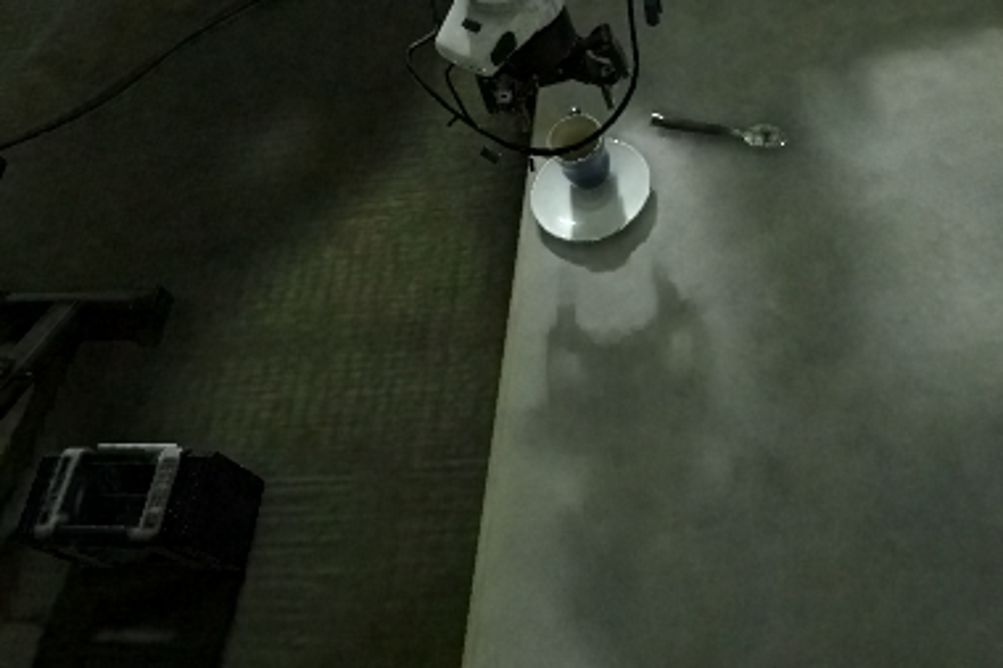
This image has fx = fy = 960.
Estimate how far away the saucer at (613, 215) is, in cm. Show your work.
Physical size: about 13.8 cm
Edge pixels: (533, 212), (648, 174)
Size in pixels = sqrt((648 - 533)^2 + (212 - 174)^2) = 121 px
Distance = focal length * physical size / size in pixels = 960 * 13.8 / 121 = 109.5 cm
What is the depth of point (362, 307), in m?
1.652
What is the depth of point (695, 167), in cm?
109.6
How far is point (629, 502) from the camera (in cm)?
91.5
